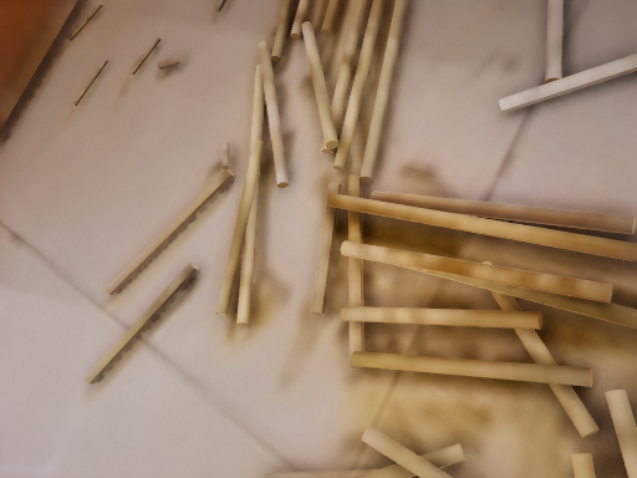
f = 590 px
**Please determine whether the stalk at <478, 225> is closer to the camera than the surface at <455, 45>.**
Yep

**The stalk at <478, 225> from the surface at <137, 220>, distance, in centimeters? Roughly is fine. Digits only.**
24

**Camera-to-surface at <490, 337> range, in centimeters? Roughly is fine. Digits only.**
24

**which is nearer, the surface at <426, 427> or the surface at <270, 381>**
surface at <426, 427>

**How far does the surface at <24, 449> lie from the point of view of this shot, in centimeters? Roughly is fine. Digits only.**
38

